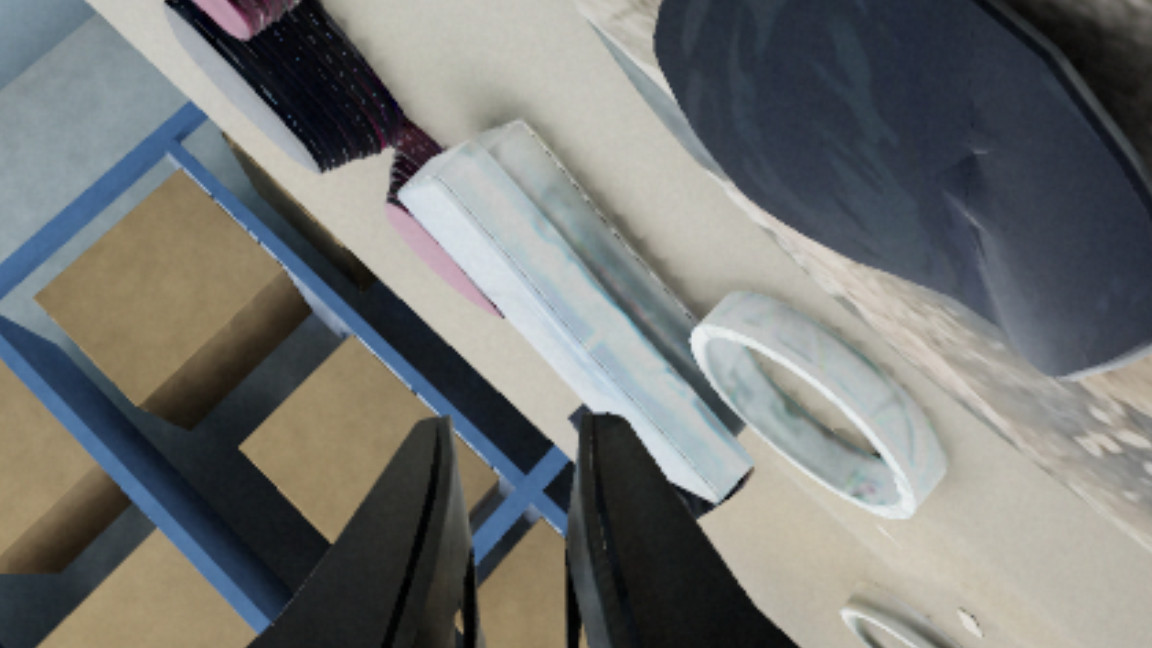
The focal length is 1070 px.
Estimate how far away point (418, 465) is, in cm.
8.9
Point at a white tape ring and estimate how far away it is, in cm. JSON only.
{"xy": [799, 333], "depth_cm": 32.9}
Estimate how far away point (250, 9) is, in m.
0.411
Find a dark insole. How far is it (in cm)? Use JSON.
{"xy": [870, 59], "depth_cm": 18.3}
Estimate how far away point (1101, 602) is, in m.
0.330
